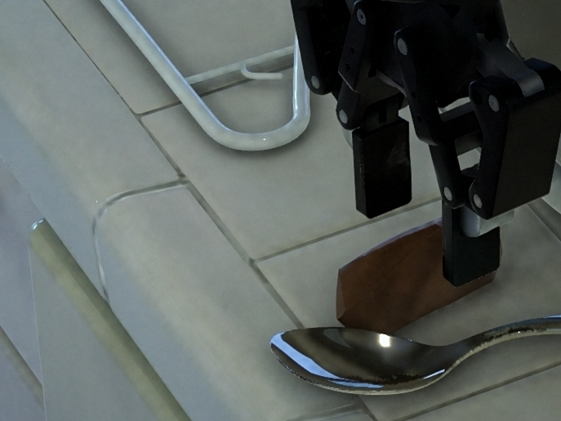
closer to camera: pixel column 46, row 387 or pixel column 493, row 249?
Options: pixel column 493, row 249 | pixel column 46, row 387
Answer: pixel column 493, row 249
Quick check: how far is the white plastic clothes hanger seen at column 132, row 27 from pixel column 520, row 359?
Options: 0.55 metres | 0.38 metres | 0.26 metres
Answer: 0.26 metres
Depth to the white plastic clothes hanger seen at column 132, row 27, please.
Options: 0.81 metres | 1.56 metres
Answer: 1.56 metres
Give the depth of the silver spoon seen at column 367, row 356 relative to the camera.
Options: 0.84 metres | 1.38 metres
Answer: 1.38 metres
